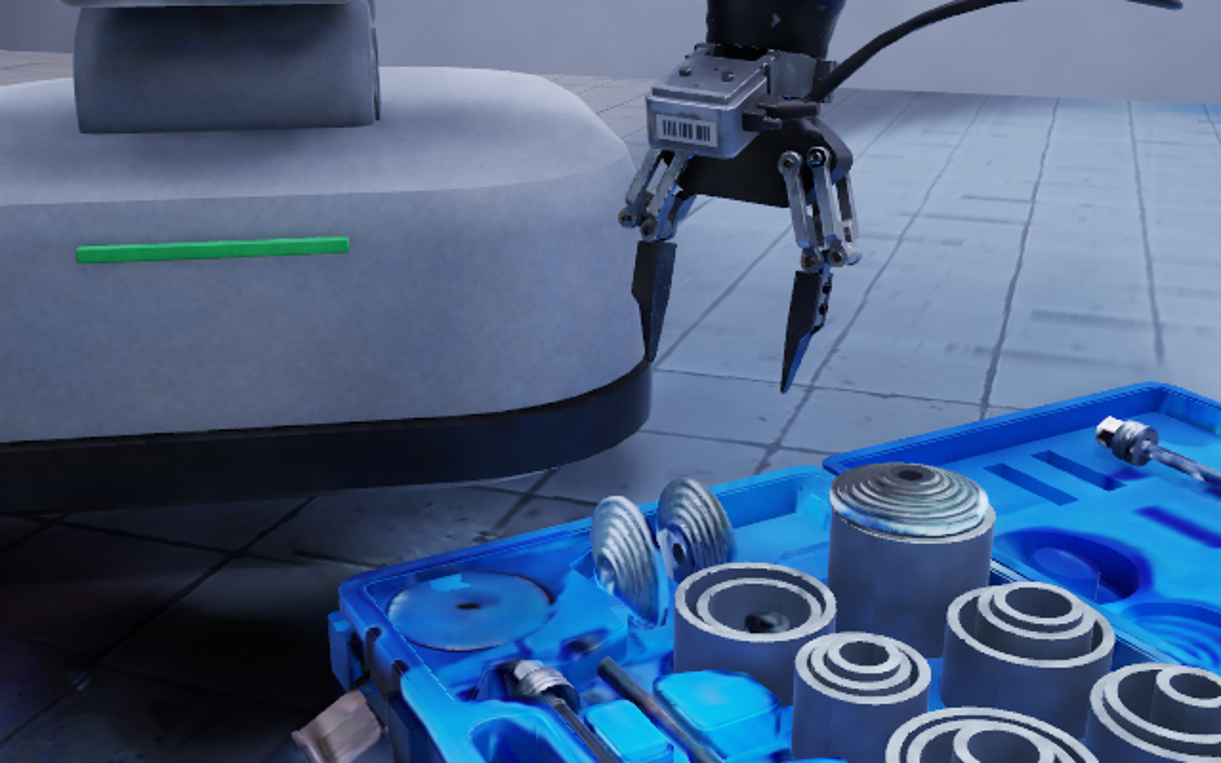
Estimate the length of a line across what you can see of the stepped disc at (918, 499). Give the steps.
Physical span ≈ 8.5 cm
Opposite edges: (829, 491), (988, 506)
Span in the image = sqrt((988 - 829)^2 + (506 - 491)^2) = 160 px
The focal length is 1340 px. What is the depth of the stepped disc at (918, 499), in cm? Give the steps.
Distance from the camera = focal length * physical span / span in the image = 1340 * 8.5 / 160 = 71.2 cm
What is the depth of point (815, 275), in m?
0.617
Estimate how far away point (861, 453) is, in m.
0.940
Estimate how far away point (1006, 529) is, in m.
0.874
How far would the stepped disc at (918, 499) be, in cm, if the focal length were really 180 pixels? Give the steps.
Distance from the camera = focal length * physical span / span in the image = 180 * 8.5 / 160 = 9.6 cm
